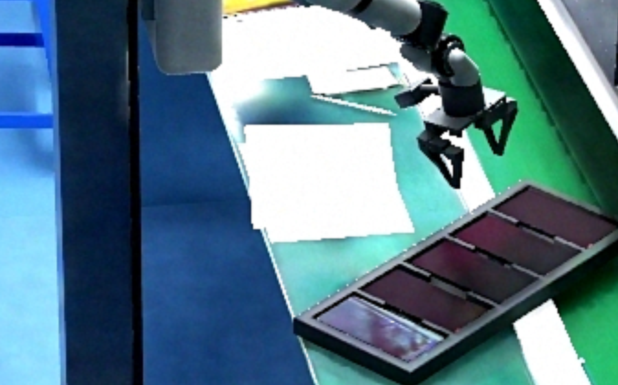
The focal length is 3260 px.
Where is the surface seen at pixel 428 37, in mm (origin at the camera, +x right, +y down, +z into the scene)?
(153, -199, 4202)

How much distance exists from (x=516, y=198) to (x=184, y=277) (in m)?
1.38

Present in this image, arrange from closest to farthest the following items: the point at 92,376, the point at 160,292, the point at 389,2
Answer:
the point at 389,2, the point at 92,376, the point at 160,292

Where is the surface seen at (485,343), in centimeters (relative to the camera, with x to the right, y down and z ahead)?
(23.2, 19.9, 429.8)

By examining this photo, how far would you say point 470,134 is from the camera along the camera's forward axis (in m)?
4.82

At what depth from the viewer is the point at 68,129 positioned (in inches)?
178.71

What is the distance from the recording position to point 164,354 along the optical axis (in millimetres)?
5620

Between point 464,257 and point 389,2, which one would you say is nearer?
point 389,2

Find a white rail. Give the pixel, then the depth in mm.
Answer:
(549, 358), 4256 mm

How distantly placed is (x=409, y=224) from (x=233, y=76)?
50.7 centimetres

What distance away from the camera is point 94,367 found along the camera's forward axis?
474.2cm

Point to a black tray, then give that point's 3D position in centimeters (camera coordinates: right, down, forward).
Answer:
(464, 338), at (20.3, 19.0, 425.1)

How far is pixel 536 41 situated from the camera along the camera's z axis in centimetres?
508.9

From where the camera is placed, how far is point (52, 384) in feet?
18.16

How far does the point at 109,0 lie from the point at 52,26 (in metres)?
0.11

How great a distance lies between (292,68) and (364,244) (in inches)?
20.79

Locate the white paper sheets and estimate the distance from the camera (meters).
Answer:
(307, 187), 4.642 meters

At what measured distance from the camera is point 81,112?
4.53 metres

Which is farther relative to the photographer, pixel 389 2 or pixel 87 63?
pixel 87 63

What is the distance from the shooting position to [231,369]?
5.58m
